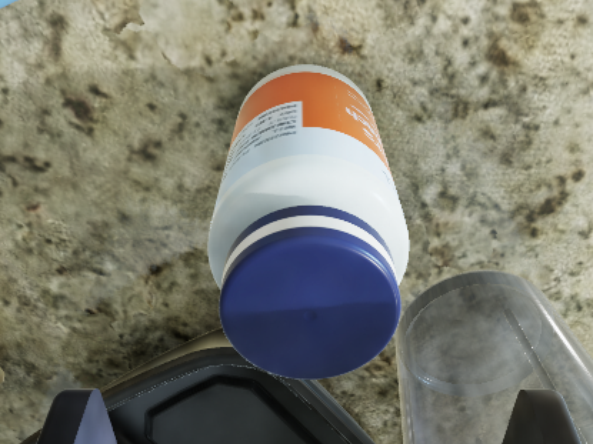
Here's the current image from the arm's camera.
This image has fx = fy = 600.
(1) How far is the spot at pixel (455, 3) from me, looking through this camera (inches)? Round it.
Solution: It's roughly 8 in from the lens.
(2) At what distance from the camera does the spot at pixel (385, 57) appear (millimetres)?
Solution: Maybe 206 mm.
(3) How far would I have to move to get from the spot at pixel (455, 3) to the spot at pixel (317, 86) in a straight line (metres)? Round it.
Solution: Just about 0.06 m.
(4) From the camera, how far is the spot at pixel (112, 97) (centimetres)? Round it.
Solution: Estimated at 21 cm.
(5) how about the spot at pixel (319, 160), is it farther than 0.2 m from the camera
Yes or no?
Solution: No.
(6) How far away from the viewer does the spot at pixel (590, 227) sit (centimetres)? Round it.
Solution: The spot at pixel (590, 227) sits about 24 cm away.
